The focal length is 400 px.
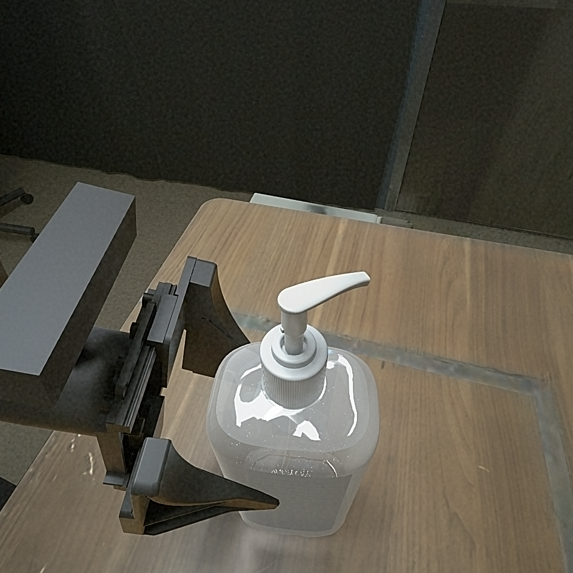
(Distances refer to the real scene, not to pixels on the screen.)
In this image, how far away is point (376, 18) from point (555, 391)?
140.8 centimetres

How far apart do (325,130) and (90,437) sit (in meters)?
1.605

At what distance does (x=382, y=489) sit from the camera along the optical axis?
1.142 ft

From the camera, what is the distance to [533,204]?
1.779 metres

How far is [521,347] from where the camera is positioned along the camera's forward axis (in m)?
0.441

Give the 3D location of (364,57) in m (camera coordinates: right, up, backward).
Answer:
(0.287, 0.846, -1.458)

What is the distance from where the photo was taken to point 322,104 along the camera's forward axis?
5.364 ft

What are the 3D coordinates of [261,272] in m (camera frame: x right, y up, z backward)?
(-0.033, 0.018, -0.520)

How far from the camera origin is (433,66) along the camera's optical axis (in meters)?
1.477

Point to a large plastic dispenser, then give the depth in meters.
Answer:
(284,465), 0.193 meters

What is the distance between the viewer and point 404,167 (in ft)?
5.850

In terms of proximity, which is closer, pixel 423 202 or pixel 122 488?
pixel 122 488

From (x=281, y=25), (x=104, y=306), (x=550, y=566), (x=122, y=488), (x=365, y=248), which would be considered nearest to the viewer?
(x=122, y=488)

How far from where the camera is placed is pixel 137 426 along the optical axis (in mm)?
200

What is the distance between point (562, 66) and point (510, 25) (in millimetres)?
241

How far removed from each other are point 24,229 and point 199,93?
993mm

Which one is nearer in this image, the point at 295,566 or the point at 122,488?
the point at 122,488

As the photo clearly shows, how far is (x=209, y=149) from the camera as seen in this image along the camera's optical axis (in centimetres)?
192.7
